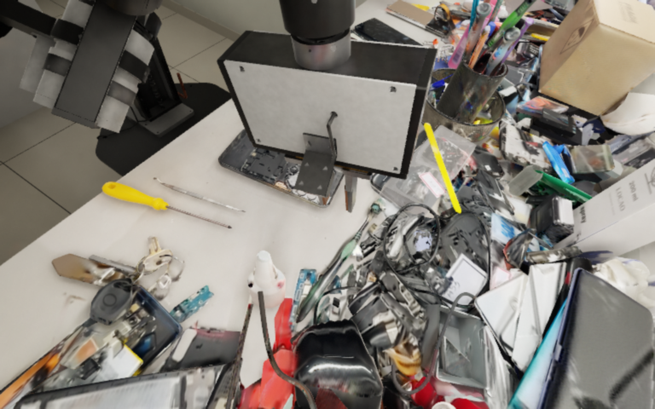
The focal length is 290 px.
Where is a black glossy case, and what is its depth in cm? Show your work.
Location: (355, 370)
Edges: (293, 365), (375, 363)
Size in the image = √((375 - 293)² + (365 - 363)²) = 82 px
Real size ≈ 7.7 cm
Depth = focal length · real size / size in the image = 290 · 7.7 / 82 = 27.2 cm
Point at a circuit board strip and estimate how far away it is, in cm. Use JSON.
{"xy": [196, 302], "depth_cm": 30.5}
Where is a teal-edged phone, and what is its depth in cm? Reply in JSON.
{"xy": [522, 397], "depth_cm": 25.2}
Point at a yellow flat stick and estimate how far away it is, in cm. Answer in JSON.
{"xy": [443, 169], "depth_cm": 40.4}
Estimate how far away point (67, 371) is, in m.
0.250
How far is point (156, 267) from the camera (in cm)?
30.7
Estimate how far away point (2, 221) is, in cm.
111.7
